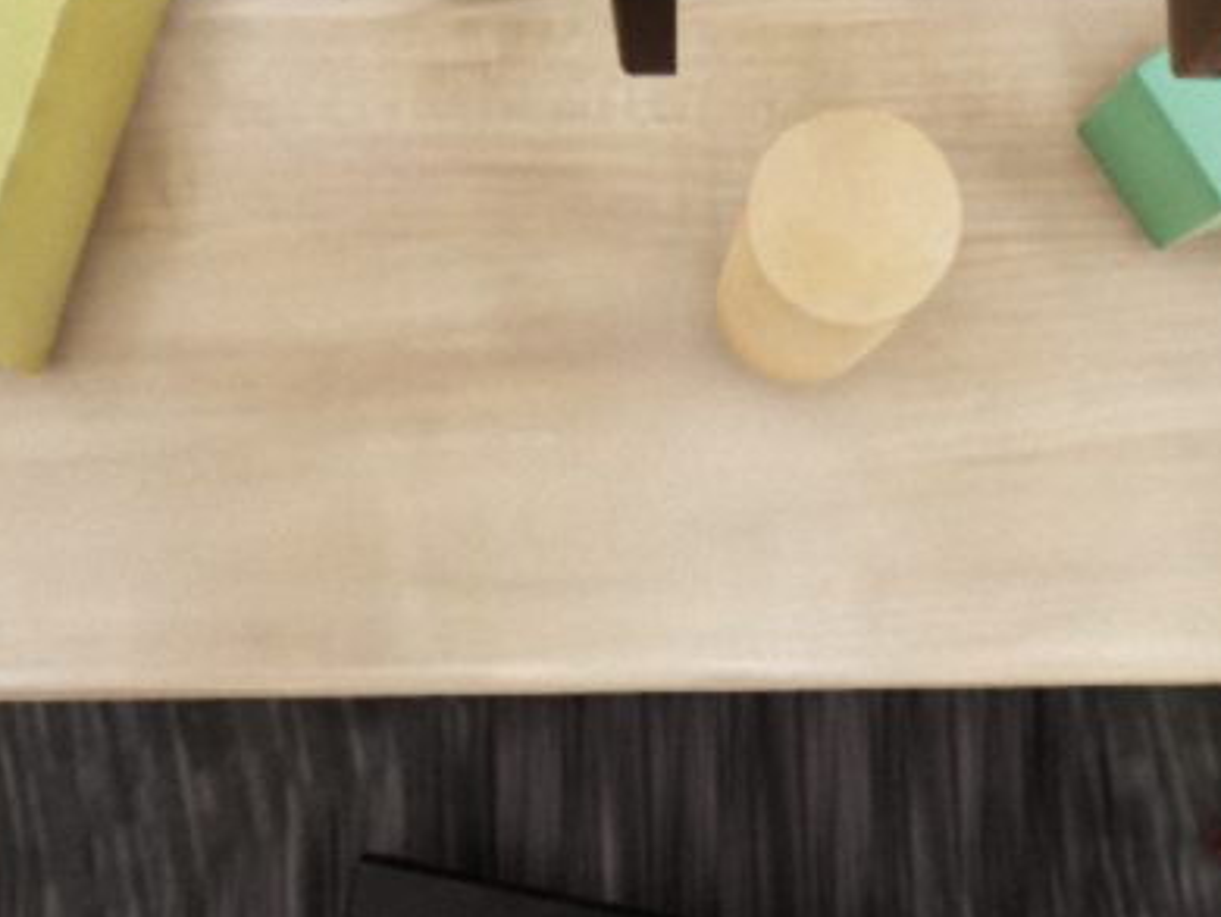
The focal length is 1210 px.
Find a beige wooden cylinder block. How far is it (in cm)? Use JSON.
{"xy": [803, 302], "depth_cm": 20.5}
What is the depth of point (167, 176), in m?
0.280
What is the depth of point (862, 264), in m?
0.206
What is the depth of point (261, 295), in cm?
27.9
